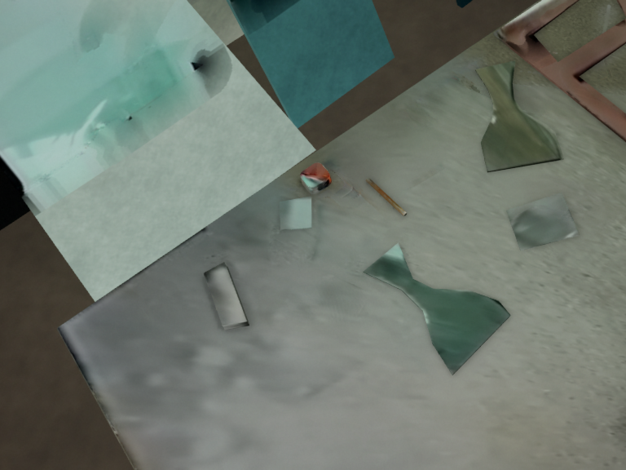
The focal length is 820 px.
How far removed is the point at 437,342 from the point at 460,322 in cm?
6.8

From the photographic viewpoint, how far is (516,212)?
195.2cm

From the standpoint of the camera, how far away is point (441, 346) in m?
1.825

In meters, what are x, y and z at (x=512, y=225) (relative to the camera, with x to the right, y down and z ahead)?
(0.464, -0.022, 1.937)

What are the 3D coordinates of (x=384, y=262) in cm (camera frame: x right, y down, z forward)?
(16.8, 6.4, 195.0)

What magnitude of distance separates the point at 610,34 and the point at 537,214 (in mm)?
561

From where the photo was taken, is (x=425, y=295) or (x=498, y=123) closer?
(x=425, y=295)

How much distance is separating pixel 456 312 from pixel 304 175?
0.520m

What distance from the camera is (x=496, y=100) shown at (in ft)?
6.933

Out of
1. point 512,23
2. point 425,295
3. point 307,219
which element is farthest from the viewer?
point 512,23

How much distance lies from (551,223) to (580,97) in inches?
14.40

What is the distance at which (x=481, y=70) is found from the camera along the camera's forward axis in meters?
2.168

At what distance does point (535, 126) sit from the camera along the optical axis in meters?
2.056

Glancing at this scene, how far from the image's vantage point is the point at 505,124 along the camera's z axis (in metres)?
2.074

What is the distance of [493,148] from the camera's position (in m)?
2.046

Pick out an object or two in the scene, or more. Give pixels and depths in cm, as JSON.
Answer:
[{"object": "small grey rectangular block", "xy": [226, 310], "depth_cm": 193.6}, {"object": "thin grey rectangular plate", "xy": [554, 218], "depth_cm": 192.7}, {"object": "small pale flat square", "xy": [293, 218], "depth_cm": 205.7}]

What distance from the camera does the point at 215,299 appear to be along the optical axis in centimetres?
195.5

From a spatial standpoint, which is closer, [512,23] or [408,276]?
[408,276]
